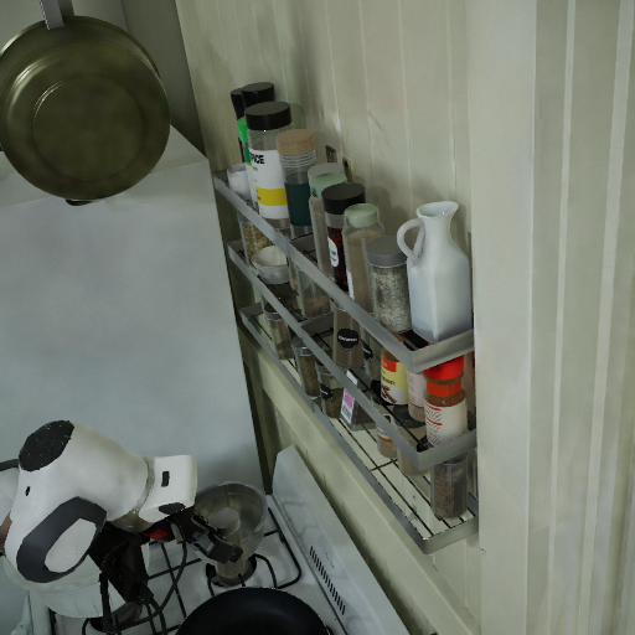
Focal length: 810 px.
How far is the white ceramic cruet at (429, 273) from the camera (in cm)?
79.7
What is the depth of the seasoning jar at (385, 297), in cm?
83.2
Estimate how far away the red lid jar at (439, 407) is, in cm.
84.9
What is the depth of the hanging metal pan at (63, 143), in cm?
110.7
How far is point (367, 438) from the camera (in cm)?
125.4
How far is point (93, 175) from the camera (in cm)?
113.2
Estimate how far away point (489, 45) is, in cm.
61.7
